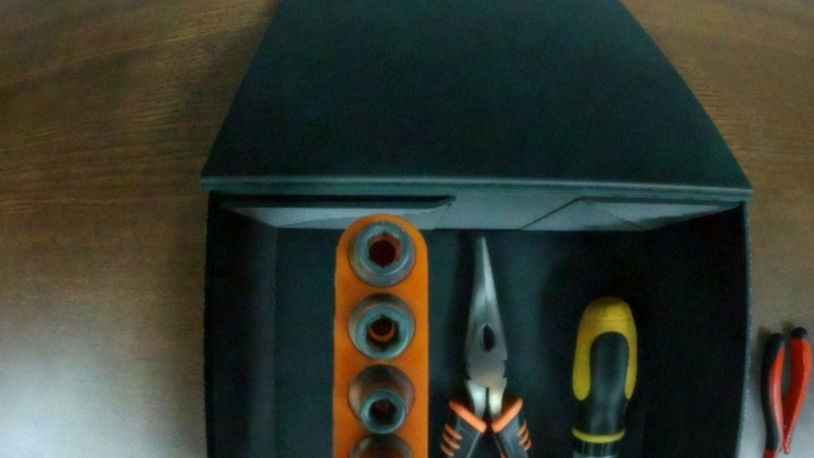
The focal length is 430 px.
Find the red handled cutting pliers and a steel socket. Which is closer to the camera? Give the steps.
Red handled cutting pliers: pixel (783, 427), depth ≈ 16.9 cm
Steel socket: pixel (402, 261), depth ≈ 6.5 cm
Compare the depths: 6.5 < 16.9
Answer: steel socket
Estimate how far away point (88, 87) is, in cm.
23.0
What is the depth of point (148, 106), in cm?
22.5
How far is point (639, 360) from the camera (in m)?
0.187
